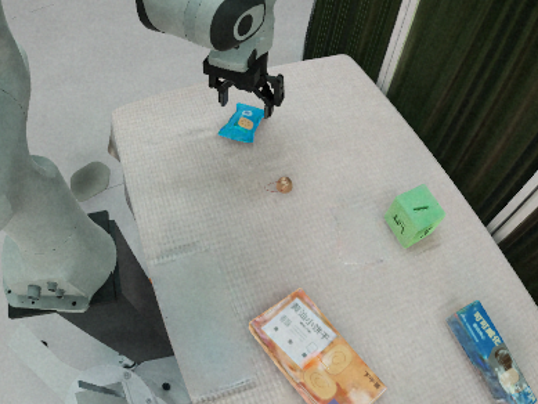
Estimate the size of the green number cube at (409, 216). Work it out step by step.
True size ~ 9.8 cm
Edges: (391, 229), (437, 199)
Size in pixels = sqrt((437 - 391)**2 + (229 - 199)**2) = 55 px
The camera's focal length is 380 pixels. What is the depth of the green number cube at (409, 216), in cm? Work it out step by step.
Depth = focal length * true size / size in pixels = 380 * 9.8 / 55 = 67.7 cm
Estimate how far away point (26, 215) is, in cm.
35.1
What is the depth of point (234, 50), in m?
0.561
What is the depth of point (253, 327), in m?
0.522
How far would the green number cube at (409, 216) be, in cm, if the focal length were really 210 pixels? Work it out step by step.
Depth = focal length * true size / size in pixels = 210 * 9.8 / 55 = 37.4 cm
